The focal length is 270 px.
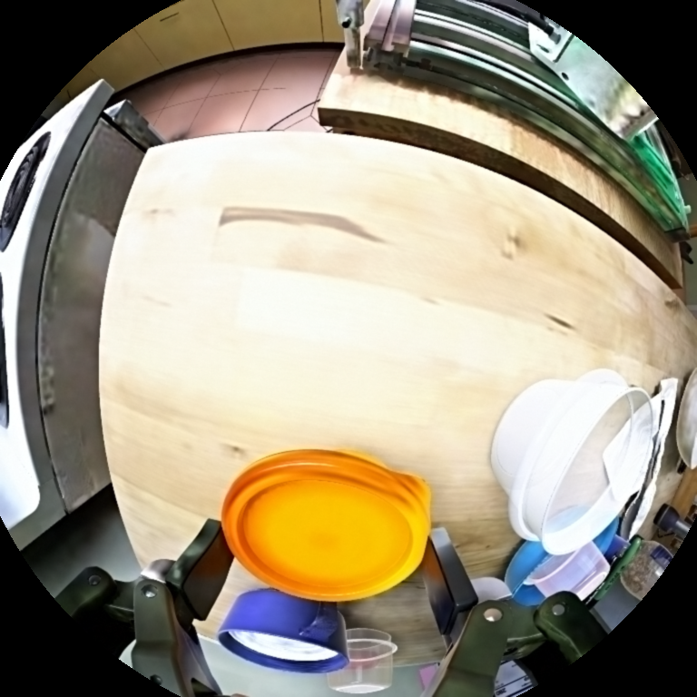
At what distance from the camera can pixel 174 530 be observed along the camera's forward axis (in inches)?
5.59

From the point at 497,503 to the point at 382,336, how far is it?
140mm

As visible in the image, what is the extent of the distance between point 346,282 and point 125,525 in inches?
11.06

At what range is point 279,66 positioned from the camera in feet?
2.959

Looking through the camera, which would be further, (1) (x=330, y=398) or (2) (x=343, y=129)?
(2) (x=343, y=129)

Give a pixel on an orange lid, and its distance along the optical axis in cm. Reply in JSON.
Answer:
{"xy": [307, 517], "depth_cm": 7.9}

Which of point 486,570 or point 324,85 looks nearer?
point 486,570

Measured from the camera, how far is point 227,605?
0.150 metres

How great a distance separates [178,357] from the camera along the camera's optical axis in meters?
0.131

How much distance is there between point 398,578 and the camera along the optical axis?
7.7cm

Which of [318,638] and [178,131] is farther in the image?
[178,131]

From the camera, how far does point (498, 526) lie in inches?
5.57

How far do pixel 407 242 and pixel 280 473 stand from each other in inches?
4.65

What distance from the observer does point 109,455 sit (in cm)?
13.7

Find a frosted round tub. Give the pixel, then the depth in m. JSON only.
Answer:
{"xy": [584, 458], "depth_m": 0.114}

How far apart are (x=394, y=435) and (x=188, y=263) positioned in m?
0.149

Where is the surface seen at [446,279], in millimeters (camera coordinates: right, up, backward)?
(50, 35, -128)

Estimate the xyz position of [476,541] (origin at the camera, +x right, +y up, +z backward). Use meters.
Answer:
(0.093, -0.140, -0.142)

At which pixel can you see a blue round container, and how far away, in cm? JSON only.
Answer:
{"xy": [271, 619], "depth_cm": 11.0}

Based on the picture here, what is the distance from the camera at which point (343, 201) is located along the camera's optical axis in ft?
0.410
